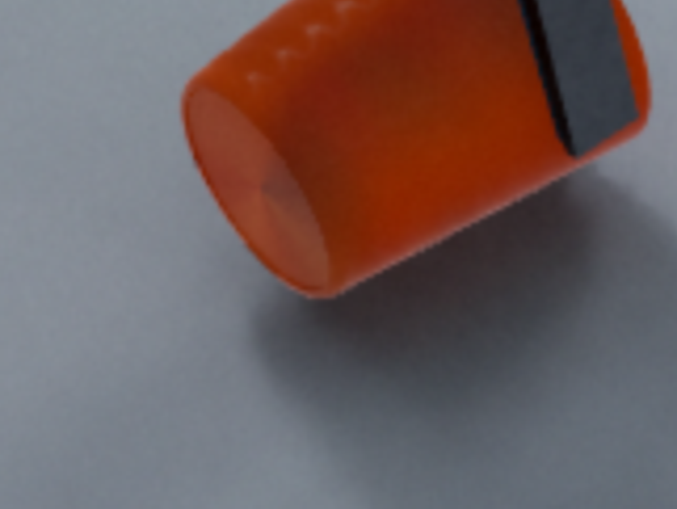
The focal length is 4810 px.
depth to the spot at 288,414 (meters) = 0.985
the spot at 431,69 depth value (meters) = 0.977
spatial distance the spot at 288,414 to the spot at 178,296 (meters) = 0.054
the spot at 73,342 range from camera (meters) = 1.020
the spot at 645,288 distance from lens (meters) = 1.001
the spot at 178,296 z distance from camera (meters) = 1.028
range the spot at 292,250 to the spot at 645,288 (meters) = 0.073
